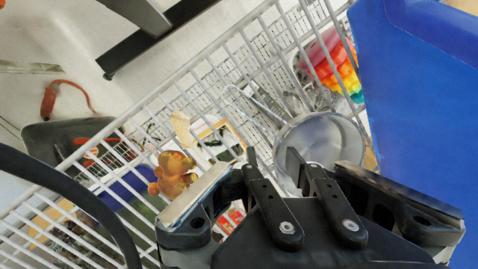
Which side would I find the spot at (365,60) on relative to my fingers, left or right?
right

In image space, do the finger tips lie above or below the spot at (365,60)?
below

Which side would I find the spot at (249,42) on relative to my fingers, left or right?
left

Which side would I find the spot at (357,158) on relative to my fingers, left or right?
right

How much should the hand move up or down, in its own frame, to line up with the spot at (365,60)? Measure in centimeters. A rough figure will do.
up 9

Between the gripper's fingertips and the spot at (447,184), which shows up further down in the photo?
the spot at (447,184)

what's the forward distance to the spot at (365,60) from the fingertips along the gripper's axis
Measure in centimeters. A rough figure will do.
2

